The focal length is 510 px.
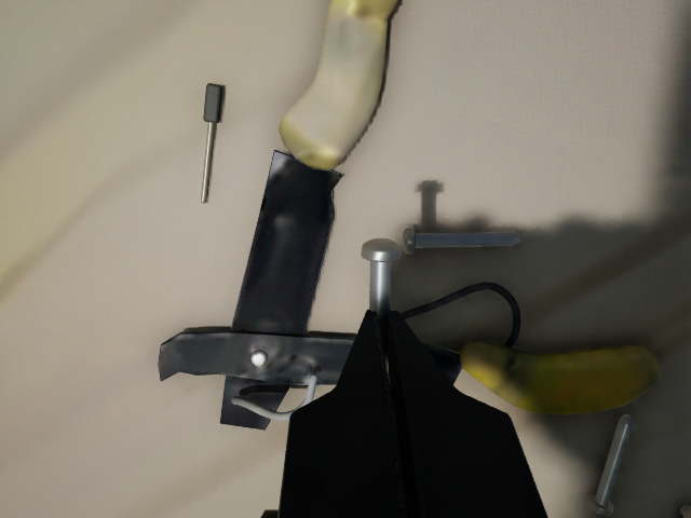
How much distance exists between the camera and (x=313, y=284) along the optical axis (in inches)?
5.61

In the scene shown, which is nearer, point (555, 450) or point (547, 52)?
point (547, 52)

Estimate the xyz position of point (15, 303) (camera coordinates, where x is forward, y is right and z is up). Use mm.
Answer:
(146, -94, -13)

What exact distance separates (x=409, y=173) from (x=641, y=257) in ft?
0.227

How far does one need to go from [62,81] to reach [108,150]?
20 mm

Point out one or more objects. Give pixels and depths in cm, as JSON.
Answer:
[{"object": "silver screw", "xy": [438, 240], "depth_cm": 13.7}]

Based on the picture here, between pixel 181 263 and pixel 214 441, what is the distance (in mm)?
56

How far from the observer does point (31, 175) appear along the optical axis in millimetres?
137

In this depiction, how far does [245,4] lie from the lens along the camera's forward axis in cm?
12.8

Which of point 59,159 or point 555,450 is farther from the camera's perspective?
point 555,450

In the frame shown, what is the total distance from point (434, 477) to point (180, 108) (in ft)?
0.371

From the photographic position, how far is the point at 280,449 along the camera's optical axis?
0.157m

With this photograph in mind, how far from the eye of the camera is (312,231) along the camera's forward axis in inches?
5.47

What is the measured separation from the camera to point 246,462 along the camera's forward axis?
0.158m

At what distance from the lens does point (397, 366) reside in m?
0.075

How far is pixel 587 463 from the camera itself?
6.25 inches

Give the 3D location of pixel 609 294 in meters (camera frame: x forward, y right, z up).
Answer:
(0.146, 0.075, -0.010)
